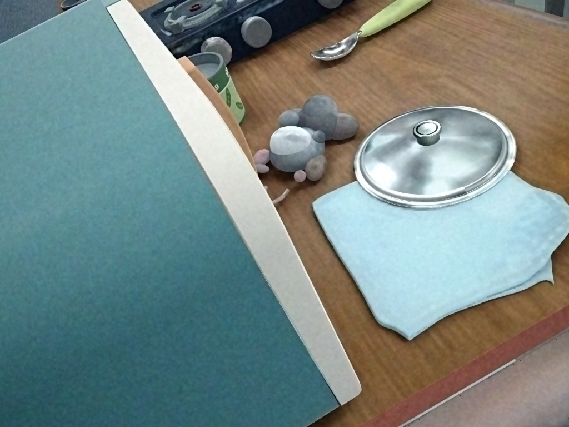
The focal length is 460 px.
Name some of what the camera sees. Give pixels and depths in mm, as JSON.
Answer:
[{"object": "light blue cloth", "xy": [375, 240], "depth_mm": 262}, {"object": "grey plush mouse", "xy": [287, 154], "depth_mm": 315}, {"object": "spoon", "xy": [374, 23], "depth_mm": 425}, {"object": "silver pot lid", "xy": [451, 142], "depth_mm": 282}]

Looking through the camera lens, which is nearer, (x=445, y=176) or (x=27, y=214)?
(x=27, y=214)

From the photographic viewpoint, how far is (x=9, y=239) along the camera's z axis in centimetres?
10.8

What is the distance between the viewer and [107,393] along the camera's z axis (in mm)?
124

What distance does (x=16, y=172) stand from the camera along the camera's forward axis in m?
0.12

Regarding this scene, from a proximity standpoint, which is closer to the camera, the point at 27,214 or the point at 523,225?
the point at 27,214

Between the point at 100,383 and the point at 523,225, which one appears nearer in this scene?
the point at 100,383

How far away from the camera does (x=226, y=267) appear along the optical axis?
11.7 centimetres

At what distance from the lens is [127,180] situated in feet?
0.36

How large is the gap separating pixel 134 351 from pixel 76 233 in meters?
0.03

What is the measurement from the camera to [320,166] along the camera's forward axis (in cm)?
31.2

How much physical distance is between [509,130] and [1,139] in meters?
0.27

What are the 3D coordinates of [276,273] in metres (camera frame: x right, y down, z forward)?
(-0.002, 0.016, 0.125)

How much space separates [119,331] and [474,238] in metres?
0.19

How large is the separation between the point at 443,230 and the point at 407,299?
0.155ft

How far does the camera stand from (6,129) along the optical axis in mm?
147

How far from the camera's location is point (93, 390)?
4.76 inches

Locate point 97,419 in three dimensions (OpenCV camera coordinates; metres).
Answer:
(-0.051, 0.057, 0.128)
